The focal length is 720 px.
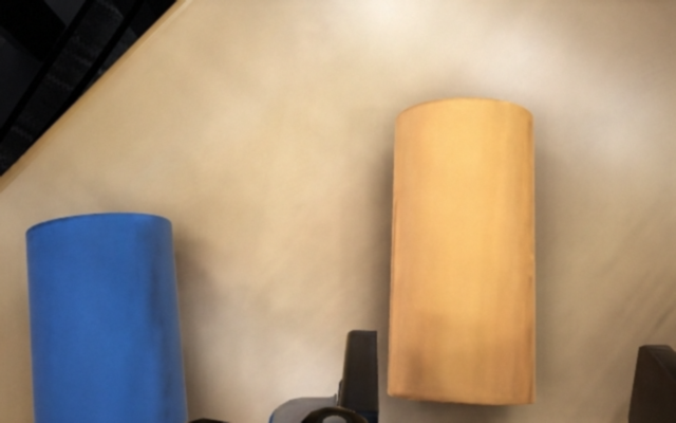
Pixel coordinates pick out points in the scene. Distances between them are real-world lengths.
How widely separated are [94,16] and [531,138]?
1.249 m

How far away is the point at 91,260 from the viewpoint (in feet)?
0.579

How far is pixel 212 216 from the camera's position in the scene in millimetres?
216

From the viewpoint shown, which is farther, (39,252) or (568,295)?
(568,295)

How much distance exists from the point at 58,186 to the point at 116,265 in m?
0.055

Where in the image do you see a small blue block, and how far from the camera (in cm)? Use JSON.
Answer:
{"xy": [87, 323], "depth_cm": 17.3}

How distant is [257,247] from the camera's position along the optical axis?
0.703ft

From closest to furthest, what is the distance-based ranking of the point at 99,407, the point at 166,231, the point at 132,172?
the point at 99,407 → the point at 166,231 → the point at 132,172

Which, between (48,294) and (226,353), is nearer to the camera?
(48,294)

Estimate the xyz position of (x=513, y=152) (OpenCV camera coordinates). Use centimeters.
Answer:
(4.5, -1.5, 18.2)

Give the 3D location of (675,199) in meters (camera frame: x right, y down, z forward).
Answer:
(0.101, -0.004, 0.214)

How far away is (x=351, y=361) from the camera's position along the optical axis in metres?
0.142

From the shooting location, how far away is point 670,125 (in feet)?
0.717

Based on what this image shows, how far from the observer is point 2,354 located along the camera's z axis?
8.27 inches

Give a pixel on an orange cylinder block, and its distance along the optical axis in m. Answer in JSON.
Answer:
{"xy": [443, 197], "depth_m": 0.179}

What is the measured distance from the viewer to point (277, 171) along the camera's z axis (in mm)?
219

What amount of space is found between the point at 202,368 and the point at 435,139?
94 mm

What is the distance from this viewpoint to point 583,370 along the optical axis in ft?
0.675

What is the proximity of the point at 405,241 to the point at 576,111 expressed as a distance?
0.076m
